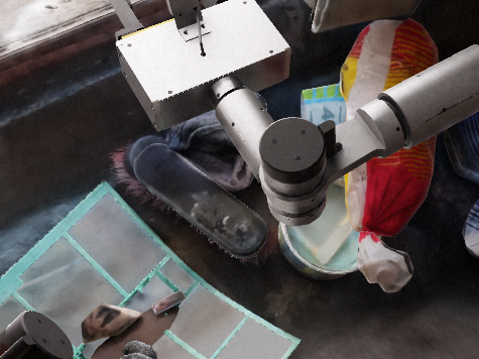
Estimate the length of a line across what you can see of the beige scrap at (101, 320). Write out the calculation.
True size ≈ 6.3 cm
Endpoints: (80, 327), (135, 310)
Size in the image = sqrt((135 - 80)^2 + (327 - 310)^2) = 58 px
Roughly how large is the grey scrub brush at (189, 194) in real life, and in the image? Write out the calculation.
True size ≈ 18.6 cm
Endpoints: (138, 155), (262, 250)
Size in the image = sqrt((262 - 138)^2 + (250 - 155)^2) = 156 px
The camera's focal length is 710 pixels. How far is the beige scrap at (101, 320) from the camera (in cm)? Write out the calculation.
Depth = focal length * true size / size in the image = 710 * 6.3 / 58 = 77.1 cm
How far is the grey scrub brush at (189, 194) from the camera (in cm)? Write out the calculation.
Depth = focal length * true size / size in the image = 710 * 18.6 / 156 = 84.7 cm
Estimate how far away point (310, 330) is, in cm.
86.8
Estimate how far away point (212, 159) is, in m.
0.868
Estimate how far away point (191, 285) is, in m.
0.863
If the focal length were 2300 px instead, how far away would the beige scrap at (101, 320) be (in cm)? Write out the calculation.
Depth = focal length * true size / size in the image = 2300 * 6.3 / 58 = 249.8 cm
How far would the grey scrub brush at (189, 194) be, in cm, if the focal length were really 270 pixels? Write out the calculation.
Depth = focal length * true size / size in the image = 270 * 18.6 / 156 = 32.2 cm
